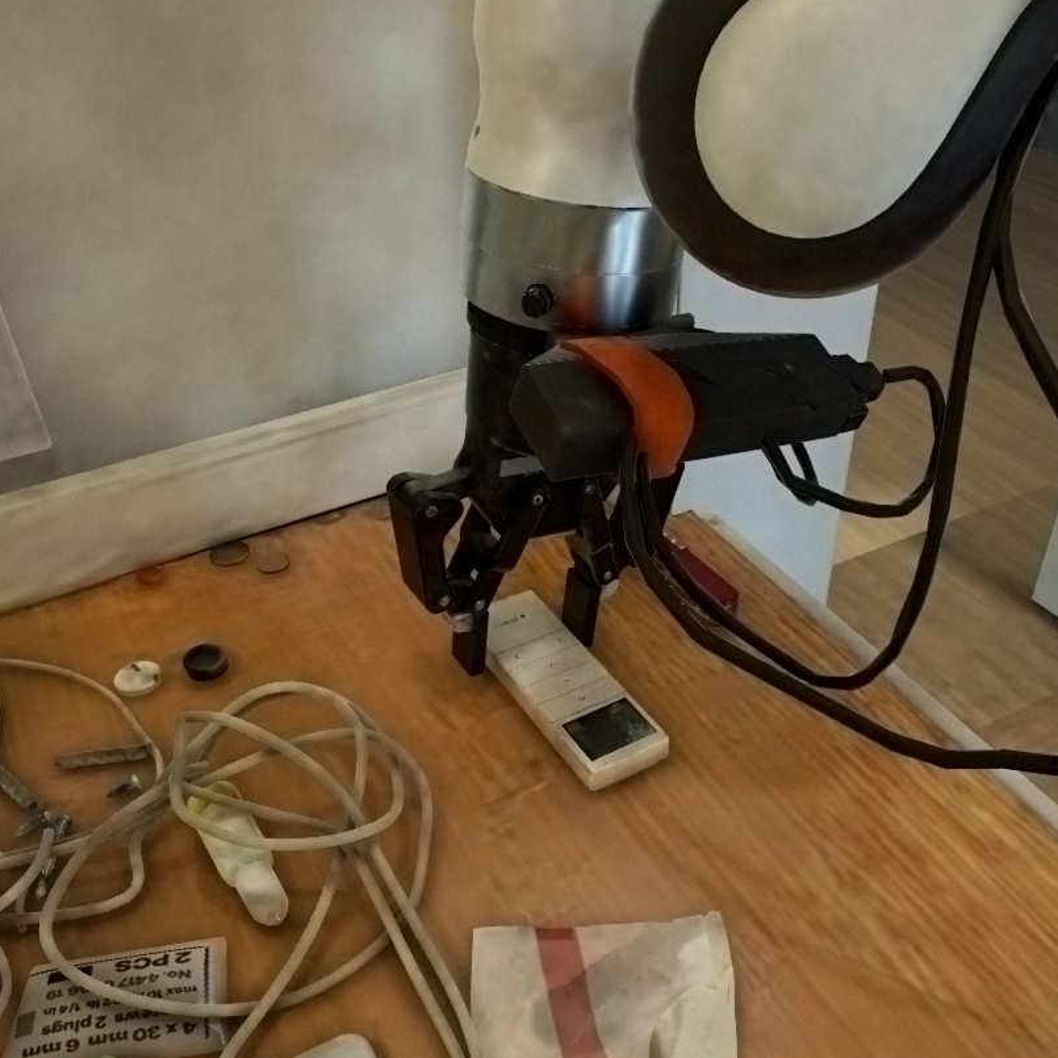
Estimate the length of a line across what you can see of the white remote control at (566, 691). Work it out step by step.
Actual size: about 4.4 cm
Edge pixels: (533, 722), (598, 662)
Size in the image = sqrt((598 - 533)^2 + (722 - 662)^2) = 88 px
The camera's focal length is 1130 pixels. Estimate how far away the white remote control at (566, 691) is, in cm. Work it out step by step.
Distance = focal length * actual size / size in the image = 1130 * 4.4 / 88 = 56.5 cm
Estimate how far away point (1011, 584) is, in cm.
179.6
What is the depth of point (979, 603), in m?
1.761
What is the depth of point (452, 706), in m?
0.551
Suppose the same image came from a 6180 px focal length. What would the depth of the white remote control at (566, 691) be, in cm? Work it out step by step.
Distance = focal length * actual size / size in the image = 6180 * 4.4 / 88 = 309.0 cm
